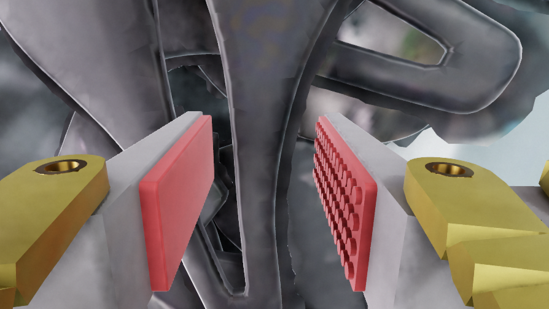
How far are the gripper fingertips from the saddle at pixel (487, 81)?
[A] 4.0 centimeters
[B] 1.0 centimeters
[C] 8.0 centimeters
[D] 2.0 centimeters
C

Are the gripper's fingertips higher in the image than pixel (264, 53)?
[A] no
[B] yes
A

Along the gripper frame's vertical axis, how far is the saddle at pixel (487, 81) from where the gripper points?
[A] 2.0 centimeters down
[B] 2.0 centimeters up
B

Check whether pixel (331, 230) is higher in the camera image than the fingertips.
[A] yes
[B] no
B

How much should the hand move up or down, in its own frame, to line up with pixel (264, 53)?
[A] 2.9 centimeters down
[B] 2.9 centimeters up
B

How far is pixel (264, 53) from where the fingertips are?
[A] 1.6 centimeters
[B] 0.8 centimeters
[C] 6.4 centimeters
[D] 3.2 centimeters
D

